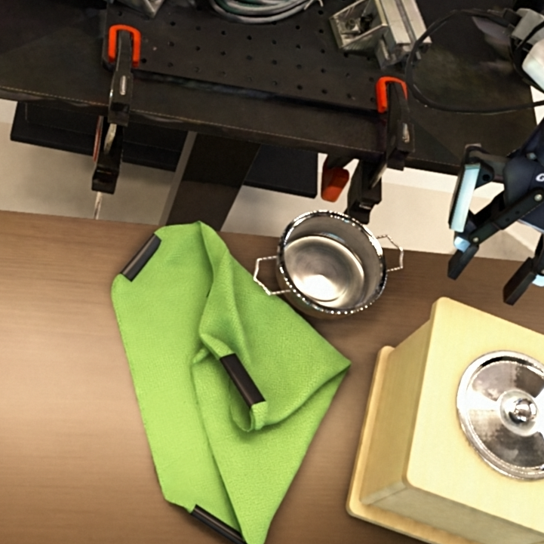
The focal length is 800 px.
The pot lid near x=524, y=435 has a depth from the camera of 22.5 in.
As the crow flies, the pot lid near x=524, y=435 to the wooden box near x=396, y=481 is 3.8 in.
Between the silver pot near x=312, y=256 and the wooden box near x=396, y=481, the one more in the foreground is the wooden box.
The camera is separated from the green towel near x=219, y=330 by 25.4 in.
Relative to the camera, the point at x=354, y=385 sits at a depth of 26.8 in.
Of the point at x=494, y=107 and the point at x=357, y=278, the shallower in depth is the point at x=494, y=107.
